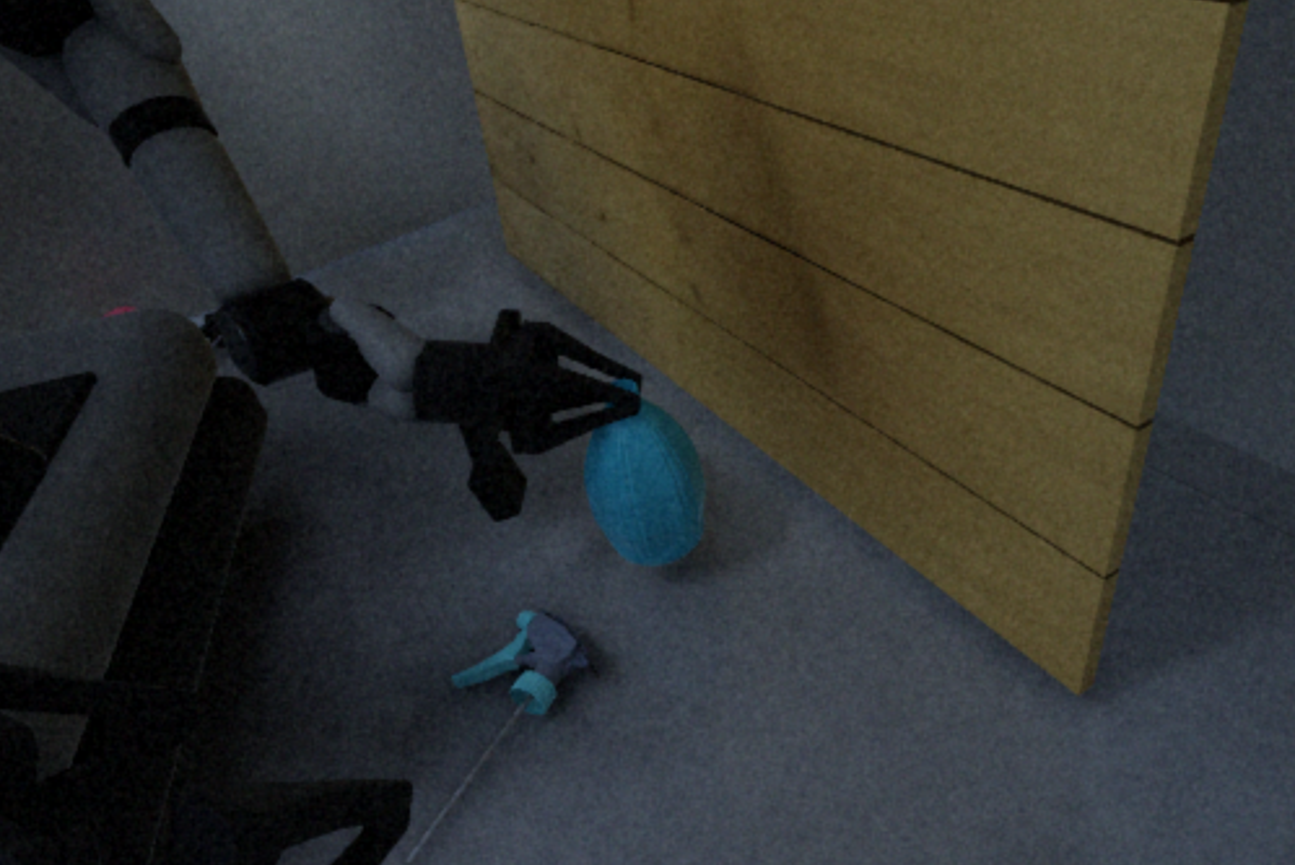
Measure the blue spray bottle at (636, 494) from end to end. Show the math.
Actual span ≈ 8.9 cm
Edges: (596, 521), (697, 454)
Span in pixels = sqrt((697 - 596)^2 + (521 - 454)^2) = 121 px
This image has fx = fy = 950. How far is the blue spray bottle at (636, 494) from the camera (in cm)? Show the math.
Distance = focal length * actual span / span in pixels = 950 * 8.9 / 121 = 69.9 cm
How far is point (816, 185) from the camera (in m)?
0.62
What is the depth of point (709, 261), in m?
0.78
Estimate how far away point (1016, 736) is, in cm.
59.4
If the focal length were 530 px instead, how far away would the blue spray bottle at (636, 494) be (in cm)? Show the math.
Distance = focal length * actual span / span in pixels = 530 * 8.9 / 121 = 39.0 cm
